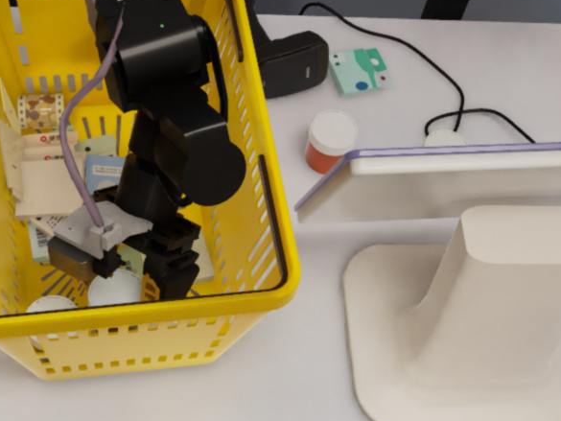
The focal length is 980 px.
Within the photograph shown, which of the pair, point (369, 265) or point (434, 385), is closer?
point (434, 385)

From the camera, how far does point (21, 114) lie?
1081 millimetres

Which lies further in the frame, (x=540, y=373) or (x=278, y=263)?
(x=540, y=373)

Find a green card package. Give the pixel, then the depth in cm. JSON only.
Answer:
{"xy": [350, 71], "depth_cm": 122.1}

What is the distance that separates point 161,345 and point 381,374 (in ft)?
0.794

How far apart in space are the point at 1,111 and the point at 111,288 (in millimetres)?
276

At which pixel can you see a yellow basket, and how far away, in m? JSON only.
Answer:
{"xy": [72, 43], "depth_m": 1.068}

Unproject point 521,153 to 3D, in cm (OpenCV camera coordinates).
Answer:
(18.8, -4.4, 77.7)

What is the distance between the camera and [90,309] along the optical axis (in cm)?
76.6

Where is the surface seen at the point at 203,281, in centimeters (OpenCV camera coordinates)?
(-8.2, 7.5, 103.2)

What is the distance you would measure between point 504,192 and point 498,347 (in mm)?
162

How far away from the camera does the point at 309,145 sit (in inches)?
44.22

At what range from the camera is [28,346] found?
822 millimetres

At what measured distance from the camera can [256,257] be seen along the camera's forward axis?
2.979 feet

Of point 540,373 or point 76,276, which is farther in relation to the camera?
point 540,373

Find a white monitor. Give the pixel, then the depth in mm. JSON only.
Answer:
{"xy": [508, 330], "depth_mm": 922}

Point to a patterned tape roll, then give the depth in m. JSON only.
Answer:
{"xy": [32, 105], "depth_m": 1.083}

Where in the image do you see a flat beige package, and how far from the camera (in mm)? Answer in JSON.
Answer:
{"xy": [11, 170], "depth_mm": 999}

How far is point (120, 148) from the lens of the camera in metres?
1.112

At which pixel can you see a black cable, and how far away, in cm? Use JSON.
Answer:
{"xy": [426, 128], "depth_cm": 119.1}

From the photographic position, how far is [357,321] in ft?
3.381

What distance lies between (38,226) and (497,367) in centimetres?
48.7

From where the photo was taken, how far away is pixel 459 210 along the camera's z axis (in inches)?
37.72
